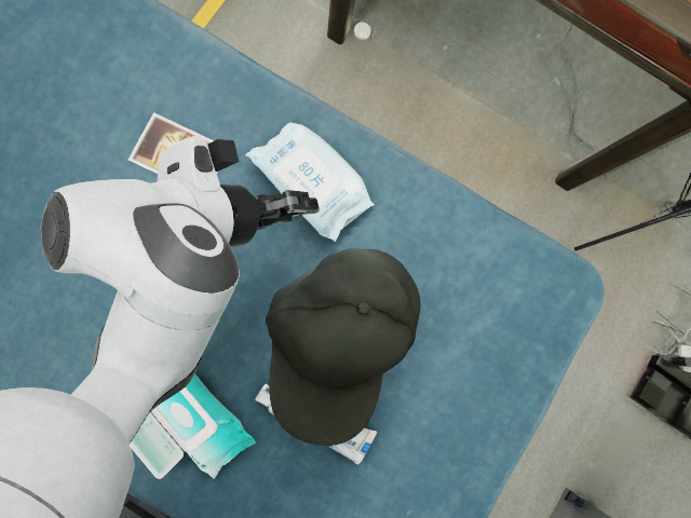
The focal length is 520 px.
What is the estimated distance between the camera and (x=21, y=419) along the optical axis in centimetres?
26.1

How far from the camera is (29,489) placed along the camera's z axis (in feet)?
0.776

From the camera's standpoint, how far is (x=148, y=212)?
18.17 inches

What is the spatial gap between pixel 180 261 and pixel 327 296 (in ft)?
0.650

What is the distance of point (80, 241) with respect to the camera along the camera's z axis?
17.27 inches

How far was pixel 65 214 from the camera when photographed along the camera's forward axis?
0.439 metres

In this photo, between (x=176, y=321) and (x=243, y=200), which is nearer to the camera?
(x=176, y=321)

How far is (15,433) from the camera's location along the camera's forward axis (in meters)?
0.253

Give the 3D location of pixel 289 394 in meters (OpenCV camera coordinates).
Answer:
(-0.071, 0.173, 0.669)

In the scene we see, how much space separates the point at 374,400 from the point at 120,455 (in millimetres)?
440

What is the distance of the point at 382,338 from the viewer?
0.578 metres

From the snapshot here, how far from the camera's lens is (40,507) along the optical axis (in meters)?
0.235

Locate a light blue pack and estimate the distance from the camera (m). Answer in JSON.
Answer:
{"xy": [305, 153], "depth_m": 0.850}

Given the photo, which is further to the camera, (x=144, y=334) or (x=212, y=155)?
(x=212, y=155)

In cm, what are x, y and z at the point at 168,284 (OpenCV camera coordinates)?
(-14.6, 2.1, 43.4)

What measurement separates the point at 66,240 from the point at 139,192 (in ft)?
0.267

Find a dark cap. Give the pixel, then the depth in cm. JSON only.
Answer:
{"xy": [338, 341], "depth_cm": 56.5}

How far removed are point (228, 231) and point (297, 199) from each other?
103mm

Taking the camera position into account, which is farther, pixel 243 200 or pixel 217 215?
pixel 243 200
